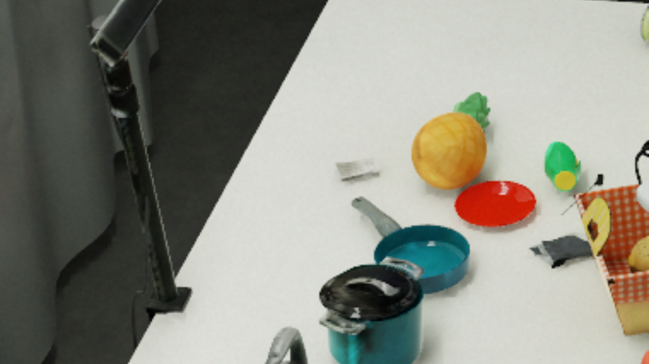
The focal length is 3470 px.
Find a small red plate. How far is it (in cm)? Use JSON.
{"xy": [494, 195], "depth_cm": 419.9}
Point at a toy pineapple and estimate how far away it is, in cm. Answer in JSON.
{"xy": [443, 146], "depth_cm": 418.1}
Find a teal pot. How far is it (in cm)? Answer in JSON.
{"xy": [373, 339], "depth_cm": 389.3}
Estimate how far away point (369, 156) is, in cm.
431.0
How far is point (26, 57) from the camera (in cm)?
524.2
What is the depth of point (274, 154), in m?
4.341
